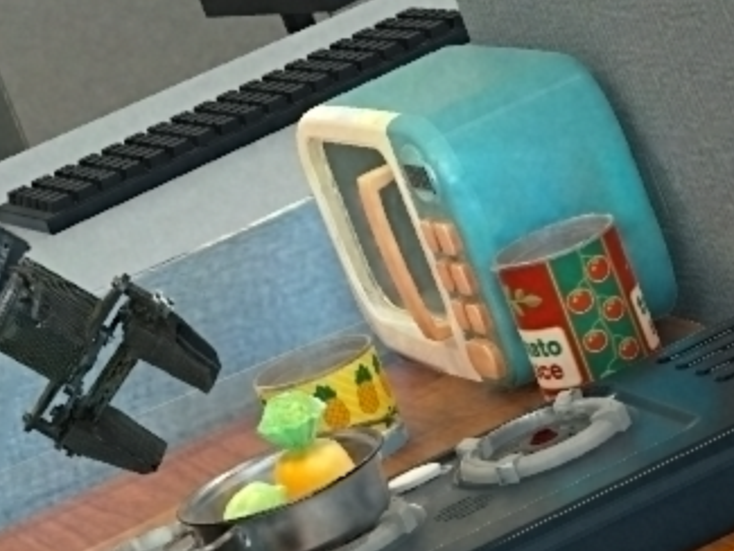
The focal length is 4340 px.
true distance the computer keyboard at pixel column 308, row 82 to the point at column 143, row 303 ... 1.0 m
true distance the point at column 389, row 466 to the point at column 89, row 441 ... 0.2 m
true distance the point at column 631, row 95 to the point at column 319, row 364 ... 0.2 m
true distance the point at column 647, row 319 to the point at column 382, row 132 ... 0.2 m
